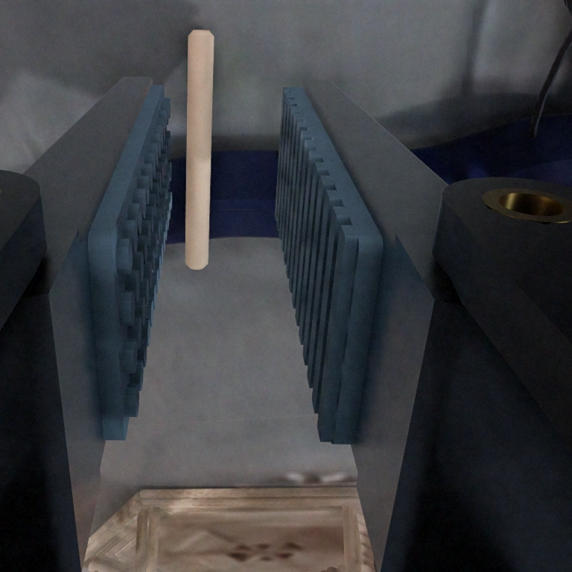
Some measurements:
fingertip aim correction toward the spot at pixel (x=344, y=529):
Right by 55mm and down by 198mm
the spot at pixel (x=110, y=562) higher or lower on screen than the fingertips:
Lower
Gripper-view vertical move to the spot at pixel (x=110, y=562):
Down
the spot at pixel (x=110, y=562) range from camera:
383mm
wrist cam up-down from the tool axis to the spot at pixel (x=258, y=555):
Down by 275mm
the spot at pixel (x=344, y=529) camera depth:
290mm
